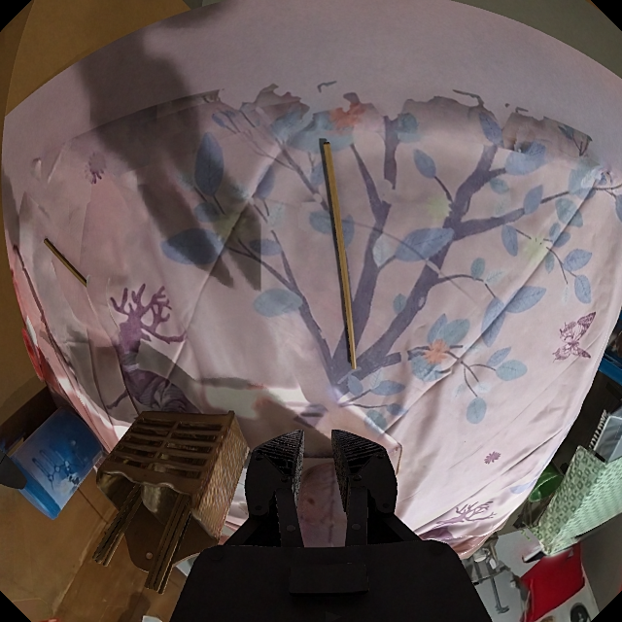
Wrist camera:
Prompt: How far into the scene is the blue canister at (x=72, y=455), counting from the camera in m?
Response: Approx. 0.315 m

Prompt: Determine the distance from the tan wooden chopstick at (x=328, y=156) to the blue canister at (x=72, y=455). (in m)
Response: Approx. 0.554 m

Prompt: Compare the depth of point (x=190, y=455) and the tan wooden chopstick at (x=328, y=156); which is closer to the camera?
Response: The tan wooden chopstick at (x=328, y=156)

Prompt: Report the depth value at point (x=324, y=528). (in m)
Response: Approx. 0.247 m

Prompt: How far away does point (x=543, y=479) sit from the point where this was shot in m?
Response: Approx. 1.097 m

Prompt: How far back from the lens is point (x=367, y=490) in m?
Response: Approx. 0.115 m

